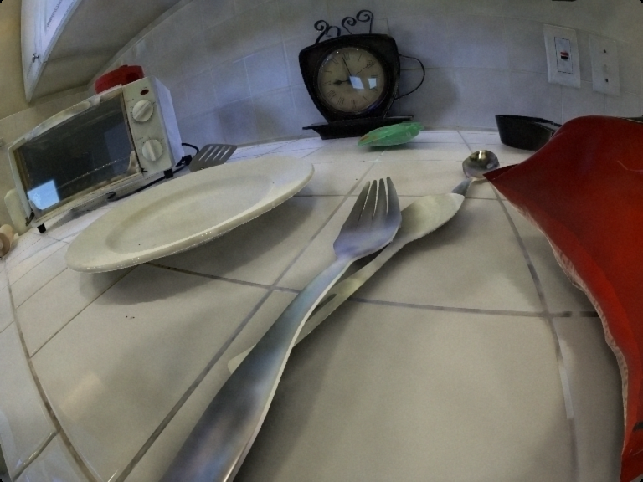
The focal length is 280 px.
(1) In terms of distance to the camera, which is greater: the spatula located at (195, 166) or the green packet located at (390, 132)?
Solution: The spatula.
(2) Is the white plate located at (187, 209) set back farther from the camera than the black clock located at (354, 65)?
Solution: No.
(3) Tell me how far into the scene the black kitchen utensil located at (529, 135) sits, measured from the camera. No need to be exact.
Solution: 26 cm.
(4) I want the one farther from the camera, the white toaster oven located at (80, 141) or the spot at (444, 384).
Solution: The white toaster oven located at (80, 141).
